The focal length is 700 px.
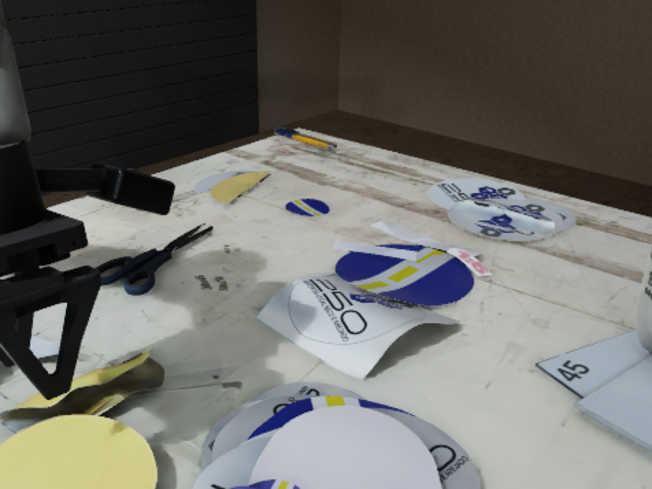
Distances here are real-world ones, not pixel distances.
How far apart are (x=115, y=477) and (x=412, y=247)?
423 mm

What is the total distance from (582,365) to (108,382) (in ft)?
1.220

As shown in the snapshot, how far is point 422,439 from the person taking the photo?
0.468 metres

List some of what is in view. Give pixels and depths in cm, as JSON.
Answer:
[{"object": "folded yellow half-round sticker", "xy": [23, 462], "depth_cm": 42.8}, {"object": "white printed sheet", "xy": [322, 311], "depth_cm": 59.1}, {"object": "narrow light grey plate", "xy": [643, 408], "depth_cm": 50.5}]

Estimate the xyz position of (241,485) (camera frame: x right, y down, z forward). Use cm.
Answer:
(-5.1, 14.7, 41.9)

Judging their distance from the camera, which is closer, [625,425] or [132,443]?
[132,443]

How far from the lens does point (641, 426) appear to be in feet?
1.597

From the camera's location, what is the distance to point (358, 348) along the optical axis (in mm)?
555

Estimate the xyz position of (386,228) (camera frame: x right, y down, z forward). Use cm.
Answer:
(6.9, -1.9, 79.6)

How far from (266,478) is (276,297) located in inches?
8.81

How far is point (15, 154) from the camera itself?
1.247 ft

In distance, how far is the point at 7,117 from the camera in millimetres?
381

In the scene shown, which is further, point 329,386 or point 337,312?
point 337,312

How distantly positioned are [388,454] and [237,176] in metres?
0.558

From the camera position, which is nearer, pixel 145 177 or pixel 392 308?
pixel 145 177

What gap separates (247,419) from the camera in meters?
0.482

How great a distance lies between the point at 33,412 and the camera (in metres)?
0.483

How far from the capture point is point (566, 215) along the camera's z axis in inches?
33.15
